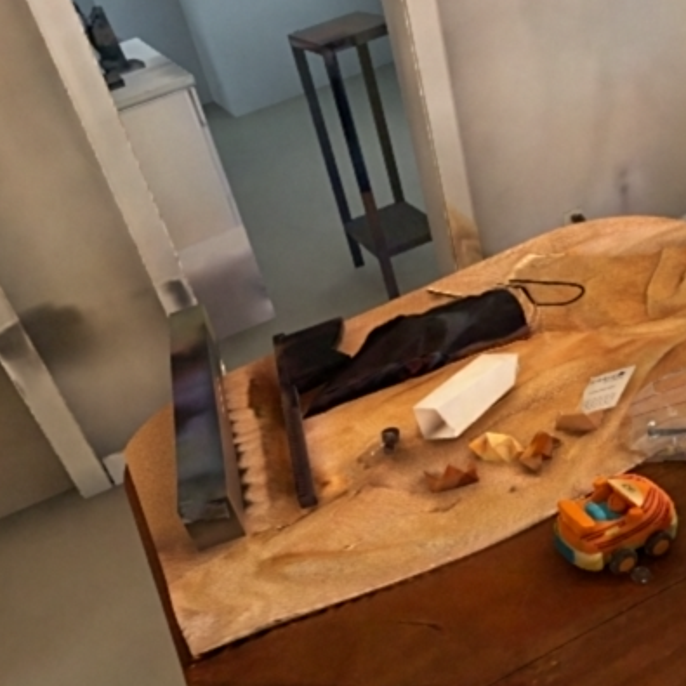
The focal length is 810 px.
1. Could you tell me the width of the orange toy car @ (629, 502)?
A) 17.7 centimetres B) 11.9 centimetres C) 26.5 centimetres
B
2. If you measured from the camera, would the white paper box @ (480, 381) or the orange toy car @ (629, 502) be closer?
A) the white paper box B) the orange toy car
B
